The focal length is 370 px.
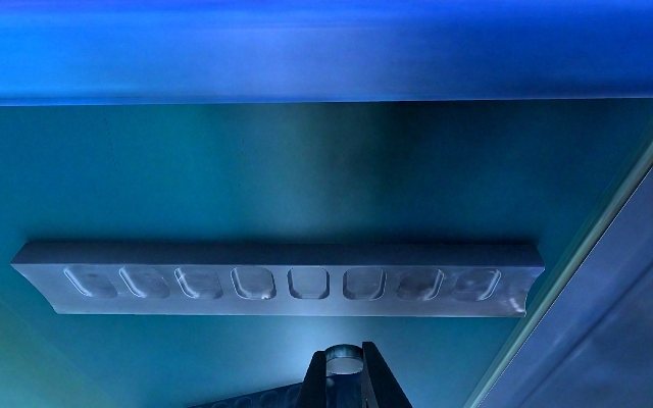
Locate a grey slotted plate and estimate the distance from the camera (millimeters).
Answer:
(363, 283), 138 millimeters

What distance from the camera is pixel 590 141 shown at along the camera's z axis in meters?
0.10

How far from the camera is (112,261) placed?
0.13m

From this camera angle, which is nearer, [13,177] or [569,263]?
[13,177]

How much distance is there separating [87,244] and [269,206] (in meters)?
0.07

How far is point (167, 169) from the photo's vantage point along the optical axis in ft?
0.37

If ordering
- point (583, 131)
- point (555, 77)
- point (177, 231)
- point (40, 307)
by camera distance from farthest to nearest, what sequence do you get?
point (40, 307)
point (177, 231)
point (583, 131)
point (555, 77)

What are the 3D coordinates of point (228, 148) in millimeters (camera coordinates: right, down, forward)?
(-28, -16, 107)

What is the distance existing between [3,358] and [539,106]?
0.927ft

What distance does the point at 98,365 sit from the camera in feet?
0.69

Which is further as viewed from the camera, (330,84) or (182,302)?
(182,302)

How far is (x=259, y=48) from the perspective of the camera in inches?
2.20

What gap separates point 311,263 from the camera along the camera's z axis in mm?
127

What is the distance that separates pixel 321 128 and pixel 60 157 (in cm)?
7.8

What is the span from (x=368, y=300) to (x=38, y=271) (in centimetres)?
11.9

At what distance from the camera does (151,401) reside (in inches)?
9.73

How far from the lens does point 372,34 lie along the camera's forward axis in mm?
54

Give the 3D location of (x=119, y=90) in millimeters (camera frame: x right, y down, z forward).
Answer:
(-34, -19, 61)
